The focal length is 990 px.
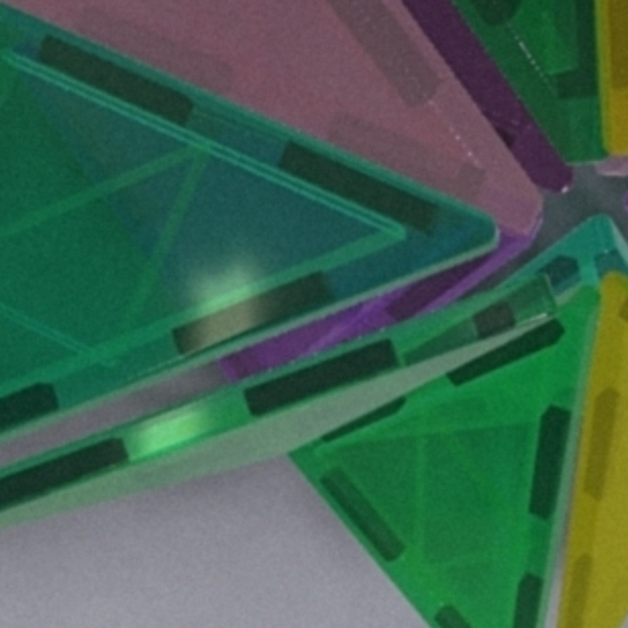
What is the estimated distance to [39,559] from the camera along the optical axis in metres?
0.190

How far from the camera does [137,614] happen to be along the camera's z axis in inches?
7.87

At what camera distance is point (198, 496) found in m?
0.185

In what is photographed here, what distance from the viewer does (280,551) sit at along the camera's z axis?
195mm

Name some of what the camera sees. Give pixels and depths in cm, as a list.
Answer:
- green triangle tile (478, 447): 14.1 cm

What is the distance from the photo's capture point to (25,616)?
7.76 inches

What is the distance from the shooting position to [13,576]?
0.191m

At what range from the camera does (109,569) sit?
193mm
